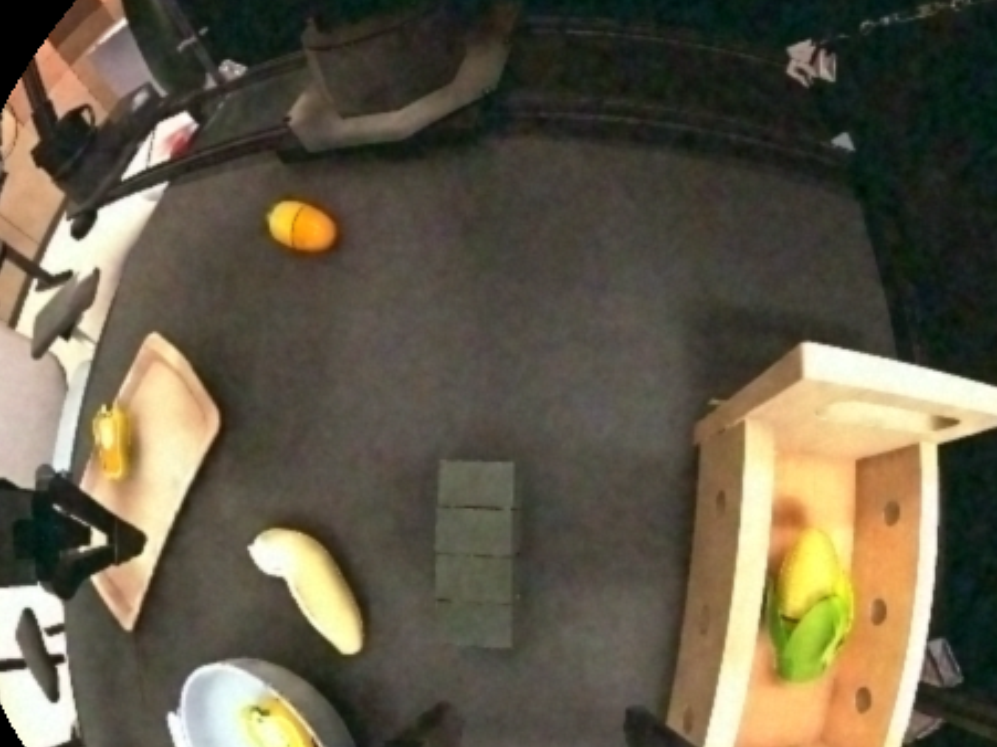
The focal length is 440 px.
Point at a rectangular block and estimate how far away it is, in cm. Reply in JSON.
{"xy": [498, 535], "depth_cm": 19.3}
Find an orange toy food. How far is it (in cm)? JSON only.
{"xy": [312, 226], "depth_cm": 24.9}
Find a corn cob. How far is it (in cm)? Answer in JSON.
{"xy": [781, 659], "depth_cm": 17.7}
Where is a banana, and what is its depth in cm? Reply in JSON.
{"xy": [330, 600], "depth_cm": 19.1}
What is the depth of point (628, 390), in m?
0.249
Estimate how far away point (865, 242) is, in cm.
28.1
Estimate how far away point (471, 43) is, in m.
0.300
